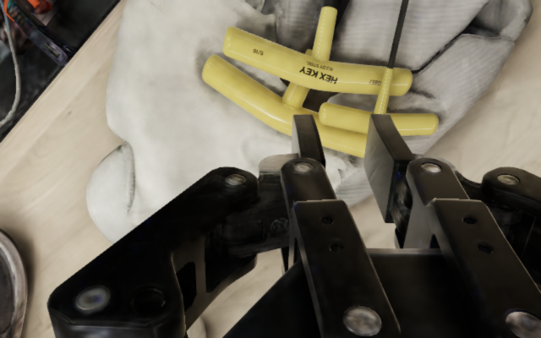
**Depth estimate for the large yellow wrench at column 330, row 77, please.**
about 300 mm

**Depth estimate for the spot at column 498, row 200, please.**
about 118 mm

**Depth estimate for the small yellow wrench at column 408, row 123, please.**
about 309 mm

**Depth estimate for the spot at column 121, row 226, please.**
about 362 mm

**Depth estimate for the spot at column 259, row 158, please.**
about 344 mm

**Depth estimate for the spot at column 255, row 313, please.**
about 83 mm

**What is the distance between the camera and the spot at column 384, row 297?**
about 78 mm

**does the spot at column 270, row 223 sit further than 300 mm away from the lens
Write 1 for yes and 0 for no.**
0

